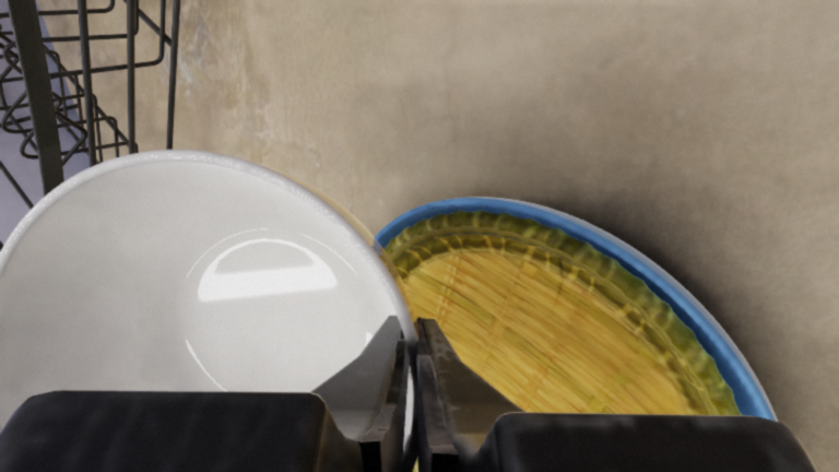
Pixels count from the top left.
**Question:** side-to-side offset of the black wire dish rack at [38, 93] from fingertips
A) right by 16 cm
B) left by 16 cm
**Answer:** B)

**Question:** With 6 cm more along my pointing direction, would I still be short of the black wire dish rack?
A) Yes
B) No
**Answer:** A)

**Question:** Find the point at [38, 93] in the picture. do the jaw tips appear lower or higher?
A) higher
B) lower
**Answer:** B)

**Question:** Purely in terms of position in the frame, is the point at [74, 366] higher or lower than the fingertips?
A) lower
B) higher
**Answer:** A)

